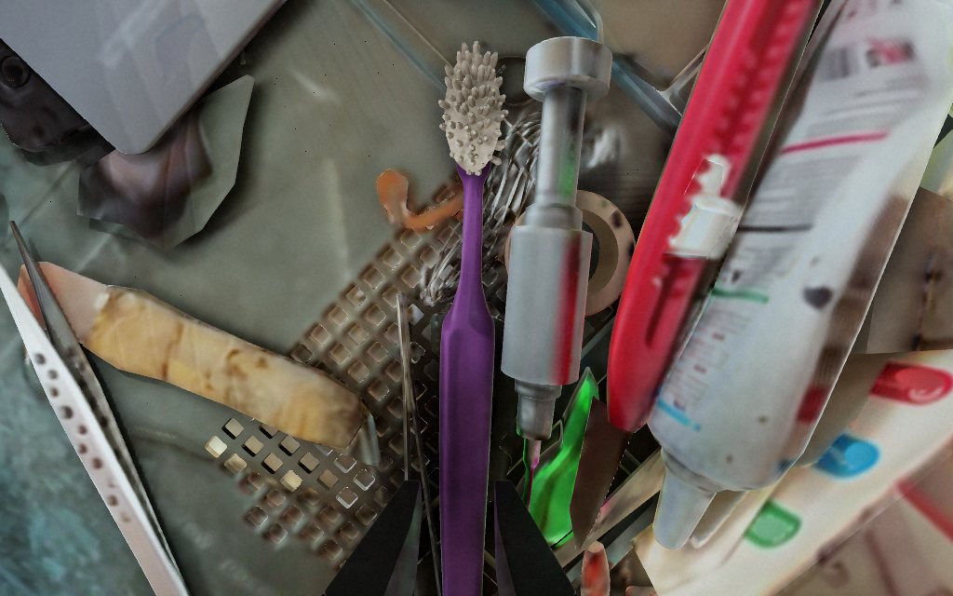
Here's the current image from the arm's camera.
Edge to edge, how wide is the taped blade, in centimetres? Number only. 2.0
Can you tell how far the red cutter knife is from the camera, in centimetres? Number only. 9.6
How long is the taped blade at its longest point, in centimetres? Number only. 9.6
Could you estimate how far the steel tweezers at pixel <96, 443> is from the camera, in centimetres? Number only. 12.2
